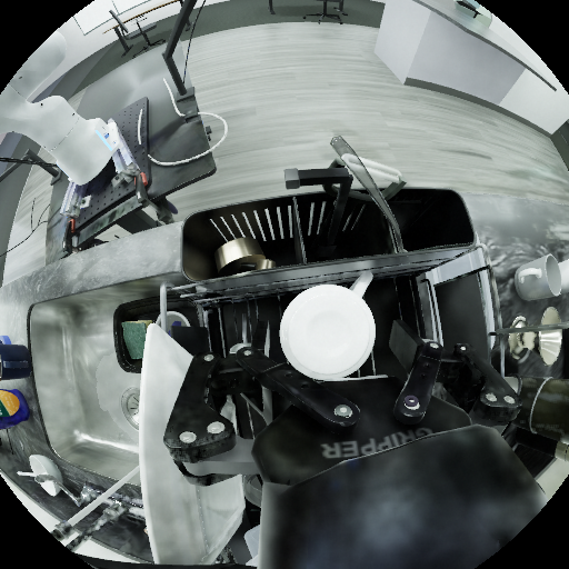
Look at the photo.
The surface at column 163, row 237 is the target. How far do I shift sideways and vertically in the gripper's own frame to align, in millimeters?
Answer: 235 mm left, 56 mm up.
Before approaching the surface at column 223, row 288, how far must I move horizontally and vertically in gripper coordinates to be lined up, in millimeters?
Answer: 86 mm left, 17 mm up.
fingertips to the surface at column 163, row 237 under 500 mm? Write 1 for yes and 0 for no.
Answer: 1
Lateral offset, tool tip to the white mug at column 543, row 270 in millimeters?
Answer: 423 mm right.
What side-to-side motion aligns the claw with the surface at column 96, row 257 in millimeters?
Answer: 397 mm left.
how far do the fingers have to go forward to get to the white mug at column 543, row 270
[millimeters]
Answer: 79 mm.
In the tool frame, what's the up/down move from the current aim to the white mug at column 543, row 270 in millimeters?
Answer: 36 mm up.
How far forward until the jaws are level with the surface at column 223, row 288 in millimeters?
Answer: 38 mm.
